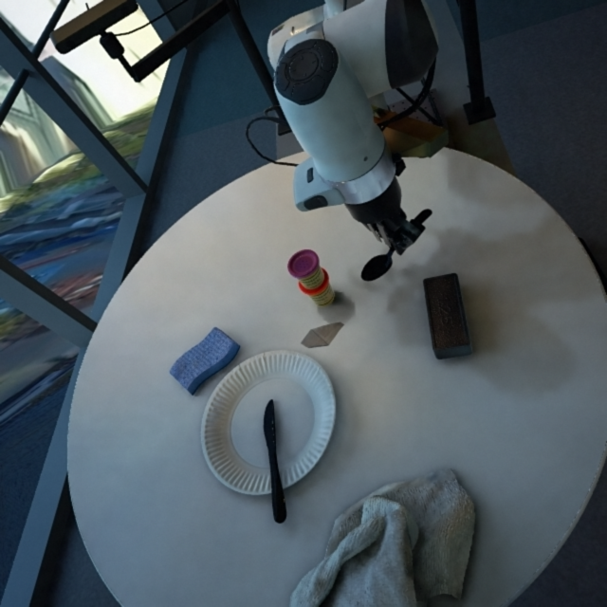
Quick check: width of the black block? ~5.1 cm
Okay, and how long is the blue sponge? ~11.4 cm
What's the biggest dimension of the black block? ~12.7 cm
How far away does the black block sit from the point where this was shot? ~72.7 cm
